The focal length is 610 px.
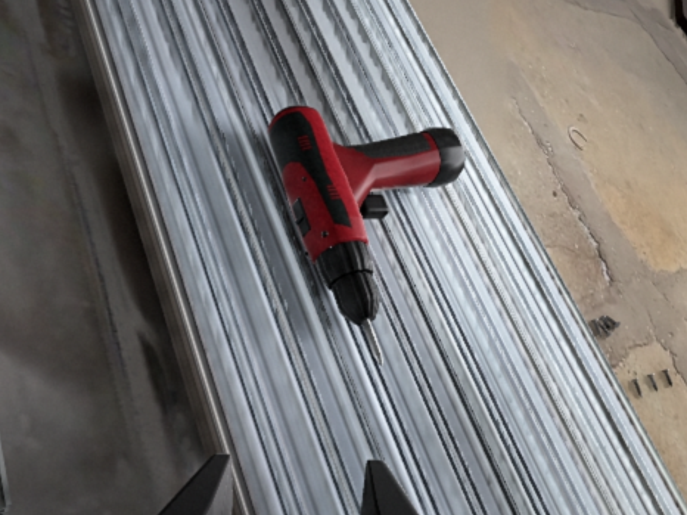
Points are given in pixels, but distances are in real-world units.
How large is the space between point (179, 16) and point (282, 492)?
0.38m

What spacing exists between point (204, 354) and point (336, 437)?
0.10 metres

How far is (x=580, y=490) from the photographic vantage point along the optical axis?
1.514 ft

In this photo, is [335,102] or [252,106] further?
[335,102]

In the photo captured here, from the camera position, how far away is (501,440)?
1.469 feet

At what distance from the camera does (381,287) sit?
466mm

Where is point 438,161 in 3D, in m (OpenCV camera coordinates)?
(0.080, -0.081, 0.513)

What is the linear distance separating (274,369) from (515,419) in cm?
19.9

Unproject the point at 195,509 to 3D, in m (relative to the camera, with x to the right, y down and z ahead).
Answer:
(-0.020, 0.034, 0.081)

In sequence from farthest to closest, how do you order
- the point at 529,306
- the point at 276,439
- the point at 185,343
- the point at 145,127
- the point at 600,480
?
the point at 529,306
the point at 600,480
the point at 145,127
the point at 185,343
the point at 276,439

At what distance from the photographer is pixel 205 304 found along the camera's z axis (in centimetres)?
38.6

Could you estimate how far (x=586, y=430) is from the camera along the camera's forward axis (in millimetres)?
494

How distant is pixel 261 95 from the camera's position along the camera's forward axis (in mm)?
508

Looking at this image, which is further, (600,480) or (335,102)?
(335,102)

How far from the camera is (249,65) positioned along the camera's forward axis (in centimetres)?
51.9

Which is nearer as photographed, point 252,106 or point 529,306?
point 252,106

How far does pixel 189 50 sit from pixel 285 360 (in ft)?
0.87

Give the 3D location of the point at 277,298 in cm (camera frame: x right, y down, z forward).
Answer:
(-4.5, 2.8, 41.5)

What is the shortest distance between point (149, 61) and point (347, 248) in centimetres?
21.2

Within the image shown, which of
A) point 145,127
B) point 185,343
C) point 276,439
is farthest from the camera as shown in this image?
point 145,127

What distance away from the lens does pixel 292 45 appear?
1.846 feet

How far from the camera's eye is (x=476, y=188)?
1.942 feet

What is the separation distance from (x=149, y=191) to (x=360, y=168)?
0.15 metres
